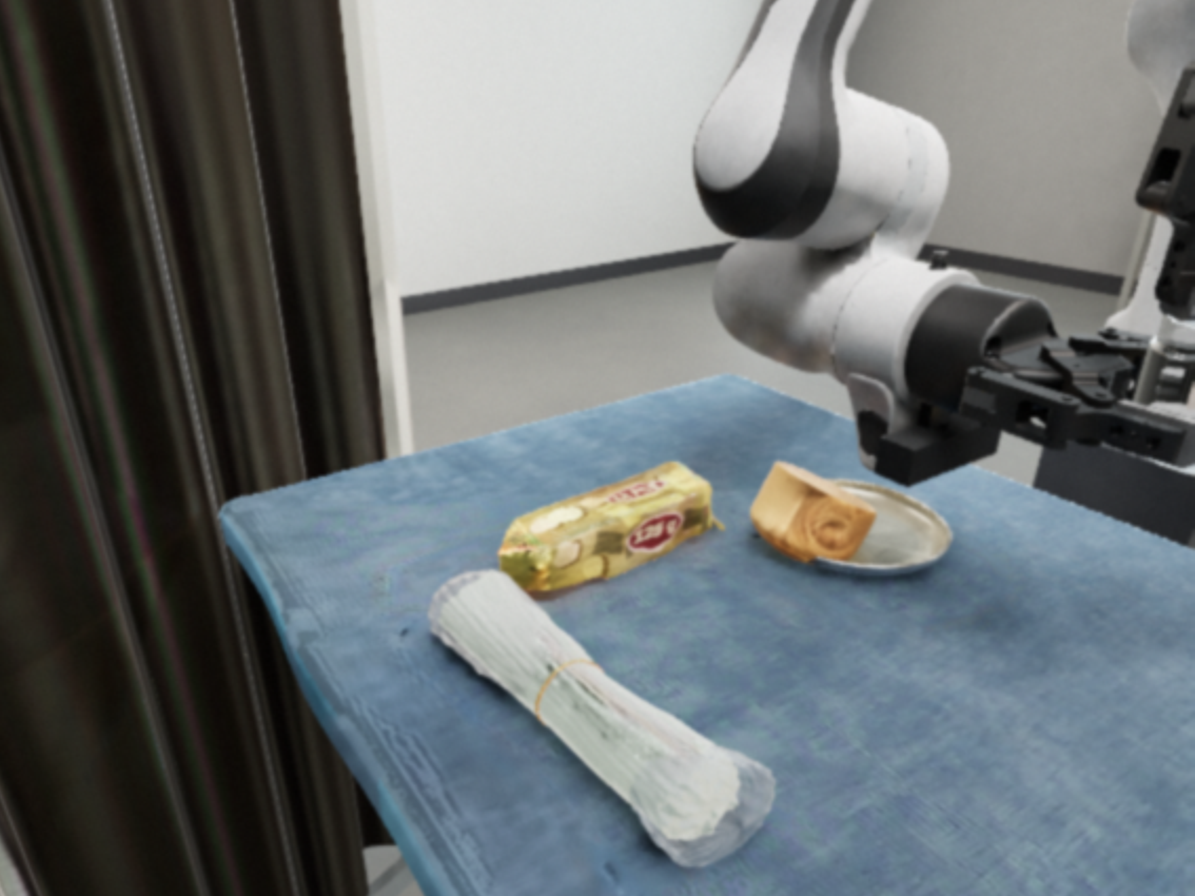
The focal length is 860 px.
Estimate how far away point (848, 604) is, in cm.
57.2
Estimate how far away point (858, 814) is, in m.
0.415
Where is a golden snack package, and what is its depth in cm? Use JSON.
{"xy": [614, 544], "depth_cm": 59.8}
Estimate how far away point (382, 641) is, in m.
0.549
